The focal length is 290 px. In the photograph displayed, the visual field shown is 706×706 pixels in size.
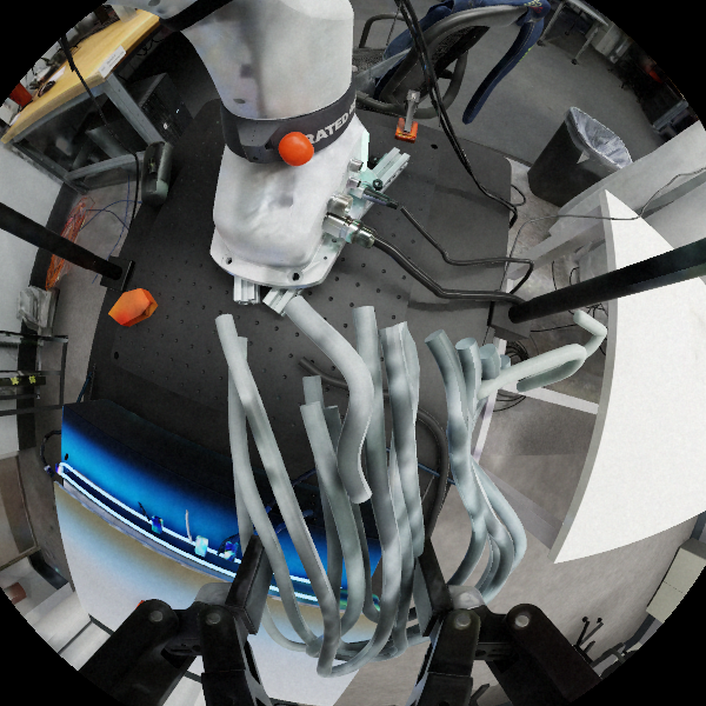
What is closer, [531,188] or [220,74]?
[220,74]

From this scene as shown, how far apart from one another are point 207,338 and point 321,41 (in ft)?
1.059

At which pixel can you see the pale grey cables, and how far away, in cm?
[345, 518], 8.3 cm

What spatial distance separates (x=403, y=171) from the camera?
1.127ft

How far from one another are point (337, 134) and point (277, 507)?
343 mm

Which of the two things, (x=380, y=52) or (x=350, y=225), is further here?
(x=380, y=52)

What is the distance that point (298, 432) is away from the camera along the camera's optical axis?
324 mm

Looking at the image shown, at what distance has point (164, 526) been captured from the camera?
23.2 cm

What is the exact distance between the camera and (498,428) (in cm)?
109.7

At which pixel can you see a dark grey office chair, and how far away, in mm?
[438, 41], 258 mm

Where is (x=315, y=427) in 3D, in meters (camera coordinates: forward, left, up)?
(0.085, 0.011, -0.022)

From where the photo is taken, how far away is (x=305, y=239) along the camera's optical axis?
0.243 m

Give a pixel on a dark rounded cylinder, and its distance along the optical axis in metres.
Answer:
(151, 185), 0.297 metres

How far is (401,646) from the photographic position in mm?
80

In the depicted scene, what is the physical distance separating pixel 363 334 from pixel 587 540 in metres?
0.650

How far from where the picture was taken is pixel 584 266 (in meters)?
0.990

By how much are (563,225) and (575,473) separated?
47.78 inches

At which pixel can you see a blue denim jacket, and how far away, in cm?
(484,93), 51.1 cm

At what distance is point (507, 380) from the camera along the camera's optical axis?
8.1 cm

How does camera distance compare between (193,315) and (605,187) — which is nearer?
(193,315)

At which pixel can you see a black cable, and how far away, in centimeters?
[465, 294], 30.3 centimeters

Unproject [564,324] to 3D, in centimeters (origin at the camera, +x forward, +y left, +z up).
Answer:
(113.2, -101.4, 13.2)
